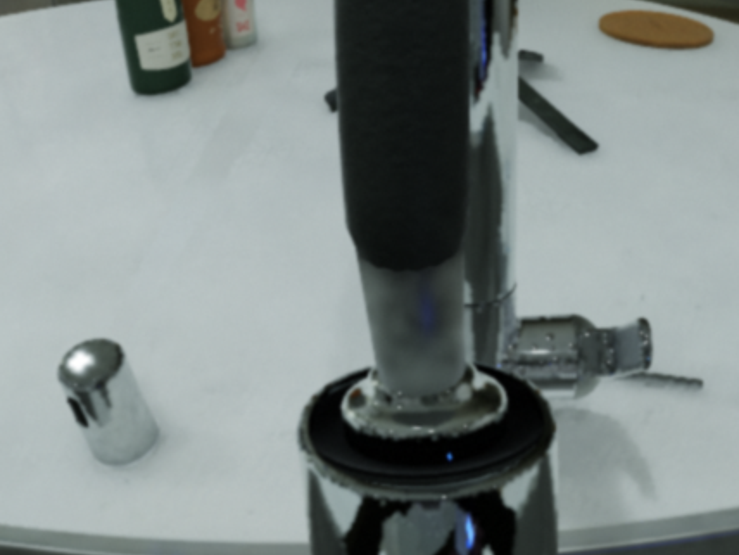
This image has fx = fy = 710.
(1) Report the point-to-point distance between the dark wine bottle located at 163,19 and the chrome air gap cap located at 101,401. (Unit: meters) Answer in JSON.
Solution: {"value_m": 0.616}
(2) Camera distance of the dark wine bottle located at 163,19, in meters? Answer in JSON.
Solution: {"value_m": 0.834}
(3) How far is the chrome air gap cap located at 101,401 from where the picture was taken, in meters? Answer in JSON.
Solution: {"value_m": 0.366}
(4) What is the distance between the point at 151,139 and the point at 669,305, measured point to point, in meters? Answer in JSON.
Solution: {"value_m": 0.576}
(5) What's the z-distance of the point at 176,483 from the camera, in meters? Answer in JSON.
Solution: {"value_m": 0.384}
